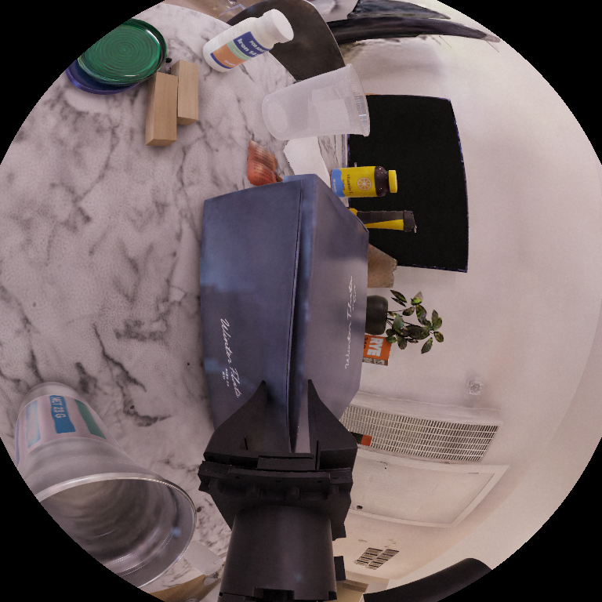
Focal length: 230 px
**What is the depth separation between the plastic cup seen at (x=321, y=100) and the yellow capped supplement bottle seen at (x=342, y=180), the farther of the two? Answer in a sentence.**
The gap is 284 mm.

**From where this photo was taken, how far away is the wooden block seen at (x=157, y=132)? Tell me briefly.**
124 mm.

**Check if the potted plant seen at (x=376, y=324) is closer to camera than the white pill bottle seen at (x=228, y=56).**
nope

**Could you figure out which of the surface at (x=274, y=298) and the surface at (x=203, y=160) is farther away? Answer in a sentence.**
The more distant is the surface at (x=203, y=160).

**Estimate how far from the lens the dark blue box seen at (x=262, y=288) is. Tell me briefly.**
Approximately 171 mm.

